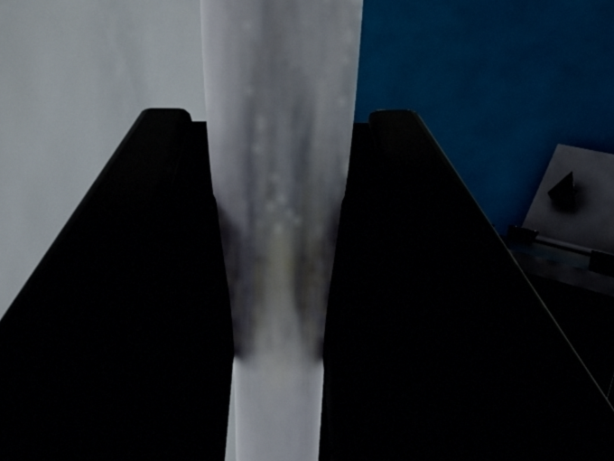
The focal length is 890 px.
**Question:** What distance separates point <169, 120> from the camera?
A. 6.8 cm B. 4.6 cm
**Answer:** A.

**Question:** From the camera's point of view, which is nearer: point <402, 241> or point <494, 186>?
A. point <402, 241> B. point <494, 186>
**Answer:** A.

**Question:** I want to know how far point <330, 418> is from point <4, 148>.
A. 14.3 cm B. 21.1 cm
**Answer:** B.

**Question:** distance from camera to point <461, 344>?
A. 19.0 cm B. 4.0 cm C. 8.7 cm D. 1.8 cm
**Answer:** B.

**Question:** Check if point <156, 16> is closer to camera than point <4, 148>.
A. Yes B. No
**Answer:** B.

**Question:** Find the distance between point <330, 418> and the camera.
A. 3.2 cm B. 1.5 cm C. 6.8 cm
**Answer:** C.

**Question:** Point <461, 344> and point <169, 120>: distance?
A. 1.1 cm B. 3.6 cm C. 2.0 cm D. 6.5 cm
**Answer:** B.

